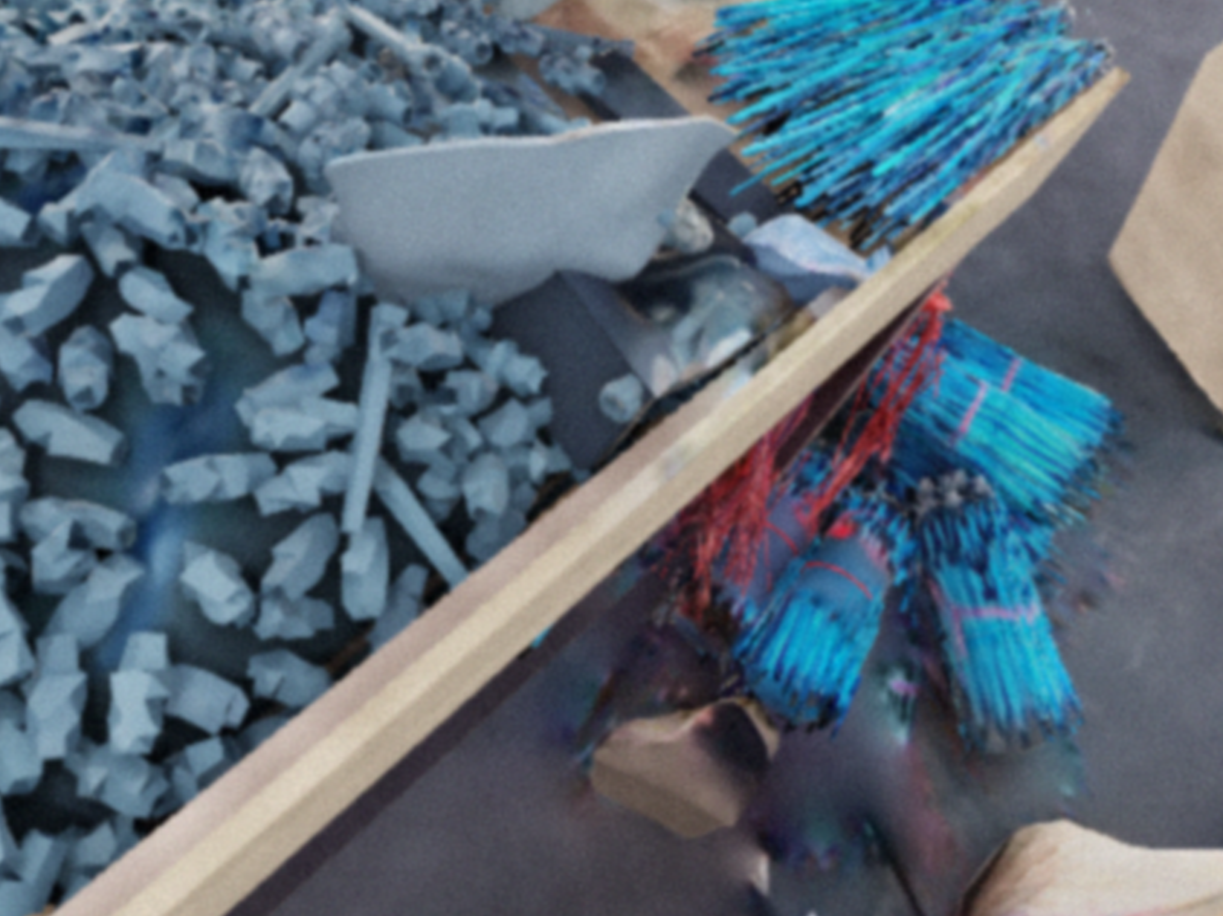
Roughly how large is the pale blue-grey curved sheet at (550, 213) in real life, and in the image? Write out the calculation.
Actual span ≈ 15.0 cm
Opposite edges: (344, 238), (686, 197)
Apparent span = sqrt((686 - 344)^2 + (238 - 197)^2) = 344 px
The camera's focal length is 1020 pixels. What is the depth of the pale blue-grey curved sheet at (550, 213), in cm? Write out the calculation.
Distance = focal length * actual span / apparent span = 1020 * 15.0 / 344 = 44.5 cm
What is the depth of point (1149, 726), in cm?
137.3
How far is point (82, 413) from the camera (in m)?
0.408
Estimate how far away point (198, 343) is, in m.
0.436
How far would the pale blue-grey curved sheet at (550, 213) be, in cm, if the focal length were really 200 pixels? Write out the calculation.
Distance = focal length * actual span / apparent span = 200 * 15.0 / 344 = 8.7 cm
